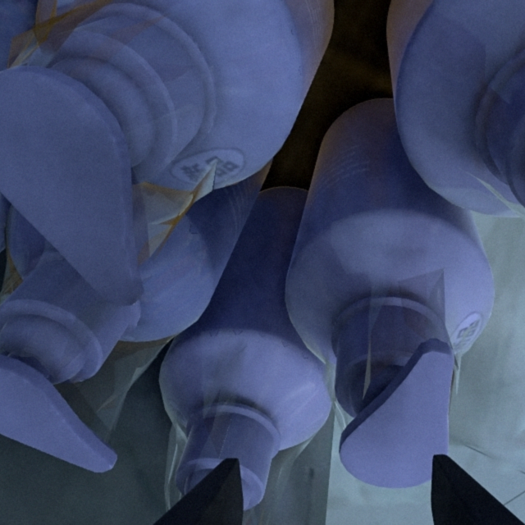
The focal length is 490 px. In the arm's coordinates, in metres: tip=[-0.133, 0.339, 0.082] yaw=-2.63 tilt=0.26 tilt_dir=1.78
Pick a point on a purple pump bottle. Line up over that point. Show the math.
Purple pump bottle: at (406, 301)
Going straight down, the gripper lands at: (347, 314)
Gap right in the image ≈ 0.018 m
Gap up in the image ≈ 0.012 m
Image right, in the arm's axes = (cos(yaw), sin(yaw)) = (cos(-2.63), sin(-2.63)) = (-0.872, -0.490)
Image up, in the arm's axes = (-sin(yaw), cos(yaw)) = (0.490, -0.872)
Move = gap right * image right + gap up * image up = 0.018 * (-0.872, -0.490) + 0.012 * (0.490, -0.872) = (-0.010, -0.019) m
Target = tip + move = (-0.133, 0.339) + (-0.010, -0.019) = (-0.143, 0.320) m
Distance to move = sqrt((-0.010)^2 + (-0.019)^2) = 0.021 m
Lined up to begin with (within 0.02 m)? 0.021 >= 0.02, so no
